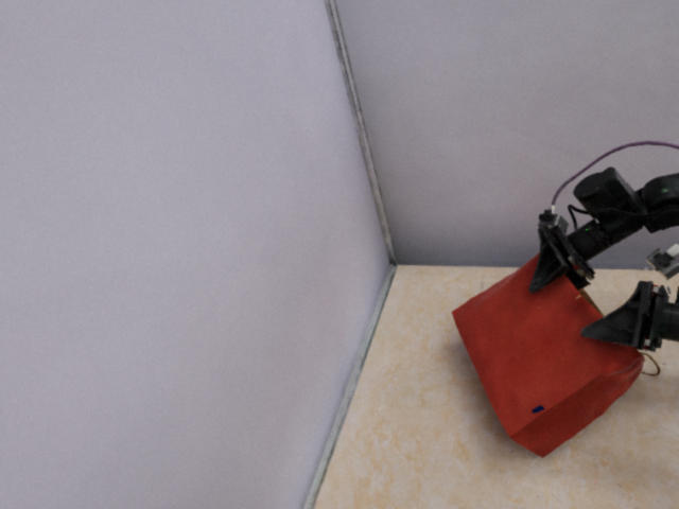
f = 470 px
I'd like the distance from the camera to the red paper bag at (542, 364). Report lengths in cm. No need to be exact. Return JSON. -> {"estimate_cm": 82}
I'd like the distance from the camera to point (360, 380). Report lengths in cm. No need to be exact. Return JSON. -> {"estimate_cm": 112}
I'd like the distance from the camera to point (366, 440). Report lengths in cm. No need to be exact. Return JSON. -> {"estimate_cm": 99}
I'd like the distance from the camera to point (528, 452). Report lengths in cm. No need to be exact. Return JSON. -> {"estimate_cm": 89}
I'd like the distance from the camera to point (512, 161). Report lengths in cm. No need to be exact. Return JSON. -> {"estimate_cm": 116}
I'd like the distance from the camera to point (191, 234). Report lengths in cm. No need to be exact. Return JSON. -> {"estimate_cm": 66}
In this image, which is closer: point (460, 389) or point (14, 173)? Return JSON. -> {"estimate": "point (14, 173)"}
